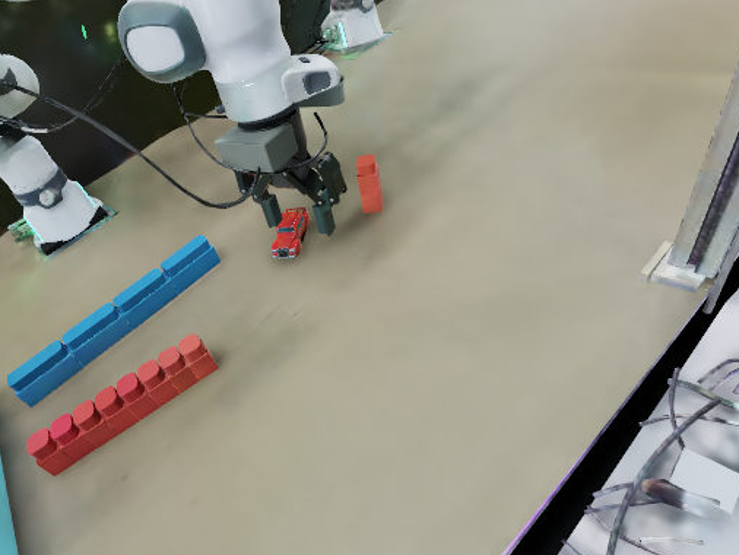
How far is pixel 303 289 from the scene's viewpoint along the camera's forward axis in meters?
0.674

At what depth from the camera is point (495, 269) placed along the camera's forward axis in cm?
66.2

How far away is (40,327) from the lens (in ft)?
2.235

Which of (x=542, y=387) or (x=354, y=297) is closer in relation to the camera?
(x=542, y=387)

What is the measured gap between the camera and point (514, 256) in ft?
2.212

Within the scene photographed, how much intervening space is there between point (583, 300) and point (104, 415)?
23.90 inches

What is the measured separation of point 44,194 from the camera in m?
0.769

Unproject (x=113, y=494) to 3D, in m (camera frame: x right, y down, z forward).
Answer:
(-0.317, 0.263, 0.481)

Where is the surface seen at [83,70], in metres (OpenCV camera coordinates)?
(-0.782, -0.572, 0.971)

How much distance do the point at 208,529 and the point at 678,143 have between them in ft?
2.738

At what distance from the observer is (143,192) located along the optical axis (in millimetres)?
960

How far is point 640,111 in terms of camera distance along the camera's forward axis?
2.827 ft

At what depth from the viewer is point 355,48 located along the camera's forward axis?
1322 millimetres

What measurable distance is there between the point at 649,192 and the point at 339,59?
0.918 m

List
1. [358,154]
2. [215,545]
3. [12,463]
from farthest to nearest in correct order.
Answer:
[358,154] > [12,463] > [215,545]

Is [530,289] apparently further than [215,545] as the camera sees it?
Yes

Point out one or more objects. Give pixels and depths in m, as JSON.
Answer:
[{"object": "blue block", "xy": [129, 303], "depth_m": 0.628}]

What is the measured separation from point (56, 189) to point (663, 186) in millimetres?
1070
